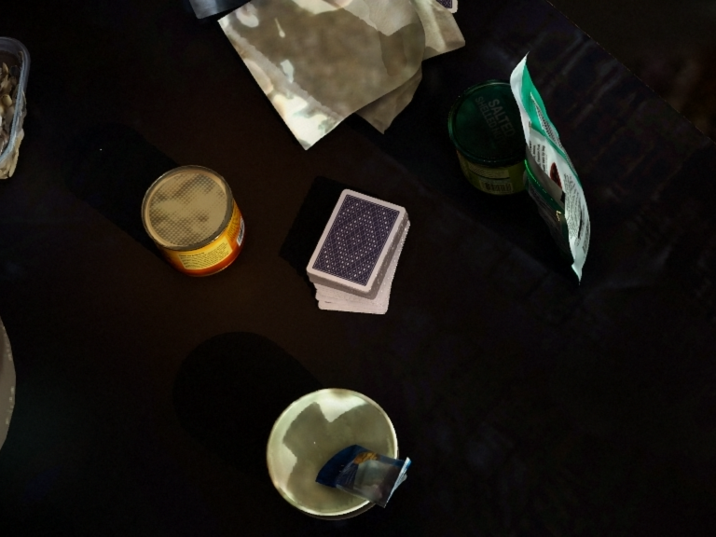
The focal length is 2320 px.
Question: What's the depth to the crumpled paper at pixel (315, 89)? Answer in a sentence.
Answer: Relative to the camera, the crumpled paper at pixel (315, 89) sits at a depth of 2.19 meters.

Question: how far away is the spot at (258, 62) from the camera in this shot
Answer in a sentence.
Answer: The estimated depth of the spot at (258, 62) from the camera is 2.21 meters.

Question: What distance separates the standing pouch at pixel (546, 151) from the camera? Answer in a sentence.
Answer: The standing pouch at pixel (546, 151) sits 1.97 meters from the camera.

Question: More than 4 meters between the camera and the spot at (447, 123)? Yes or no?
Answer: no

